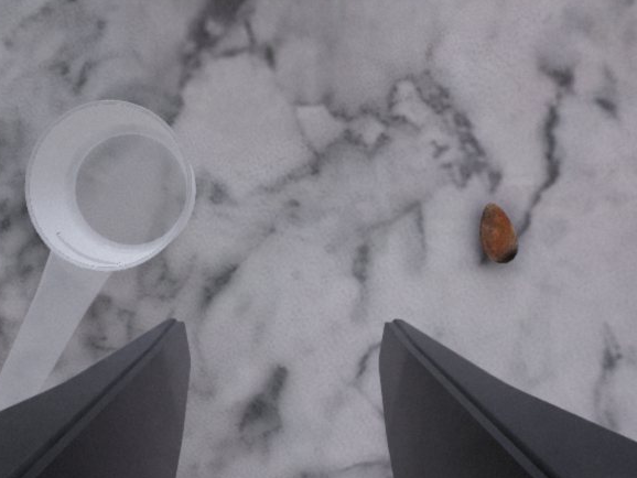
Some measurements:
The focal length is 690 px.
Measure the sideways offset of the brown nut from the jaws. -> Right by 7.8 cm.
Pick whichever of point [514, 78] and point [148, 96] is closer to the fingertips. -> Point [148, 96].
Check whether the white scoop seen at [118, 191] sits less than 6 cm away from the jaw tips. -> No.
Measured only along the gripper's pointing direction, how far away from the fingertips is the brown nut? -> 10.6 cm.
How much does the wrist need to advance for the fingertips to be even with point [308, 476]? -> 4.7 cm.
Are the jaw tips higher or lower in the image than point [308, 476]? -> Higher.
